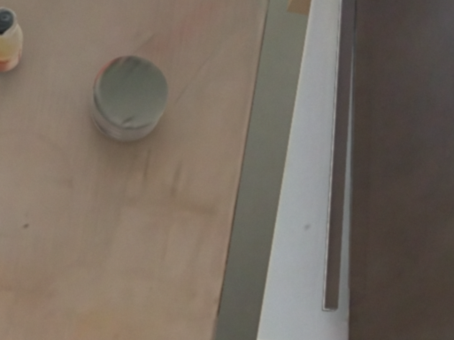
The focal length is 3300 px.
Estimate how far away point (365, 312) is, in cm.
459.4
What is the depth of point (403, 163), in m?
4.615
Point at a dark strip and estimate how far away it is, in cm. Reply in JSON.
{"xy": [345, 88], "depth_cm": 461.4}
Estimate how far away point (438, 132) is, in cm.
462.0
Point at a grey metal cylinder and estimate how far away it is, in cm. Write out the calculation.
Pixel: (119, 87)
Edges: (92, 89), (165, 107)
Size in pixels = √((165 - 92)² + (107 - 89)²) = 75 px
Physical size ≈ 10.0 cm
Distance = focal length · physical size / size in pixels = 3300 · 10.0 / 75 = 440.0 cm
